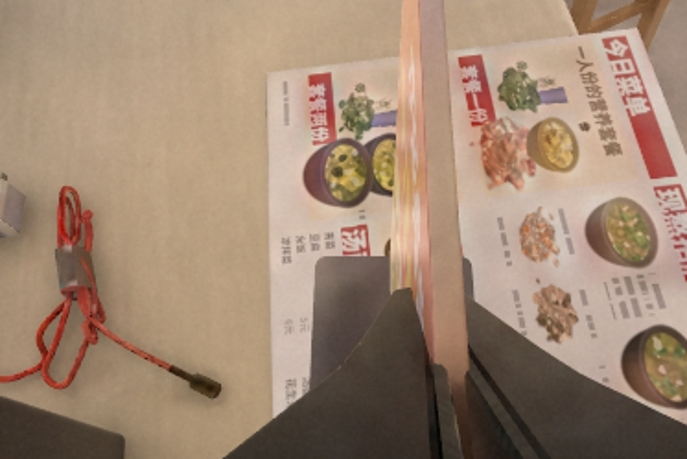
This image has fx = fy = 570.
Q1. Would the gripper still be short of the red charging cable at [78, 284] after advancing 37 centimetres in the direction it points?
A1. nope

Q2. Which way to the red charging cable at [78, 284] from the tool tip, left or right?
A2. left

